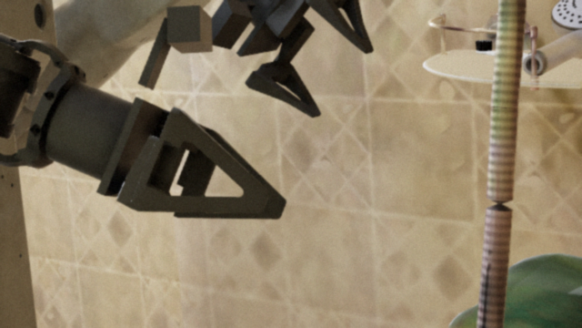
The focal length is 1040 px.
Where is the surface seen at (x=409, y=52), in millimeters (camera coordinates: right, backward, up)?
(147, -1292, 138)

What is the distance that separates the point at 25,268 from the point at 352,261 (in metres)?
0.472

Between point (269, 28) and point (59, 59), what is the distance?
397 mm

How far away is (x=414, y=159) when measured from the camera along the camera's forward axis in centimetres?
131.8

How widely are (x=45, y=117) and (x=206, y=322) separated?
956mm

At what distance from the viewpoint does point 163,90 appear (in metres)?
1.558

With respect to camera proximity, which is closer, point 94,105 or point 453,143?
point 94,105

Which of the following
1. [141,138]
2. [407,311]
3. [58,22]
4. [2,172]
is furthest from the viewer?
[407,311]

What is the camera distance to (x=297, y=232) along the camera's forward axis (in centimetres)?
145.5

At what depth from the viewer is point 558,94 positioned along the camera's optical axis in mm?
1186

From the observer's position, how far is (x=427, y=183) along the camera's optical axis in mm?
1313

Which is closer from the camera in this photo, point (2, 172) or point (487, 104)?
point (2, 172)

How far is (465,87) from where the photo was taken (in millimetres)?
1255

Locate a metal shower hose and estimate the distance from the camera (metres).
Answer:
[508,81], 0.501 metres

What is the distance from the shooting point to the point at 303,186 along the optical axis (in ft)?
4.702

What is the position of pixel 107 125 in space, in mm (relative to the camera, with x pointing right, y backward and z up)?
(-120, -680, 25)

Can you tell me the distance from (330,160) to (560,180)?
0.323 meters

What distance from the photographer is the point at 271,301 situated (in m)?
1.509
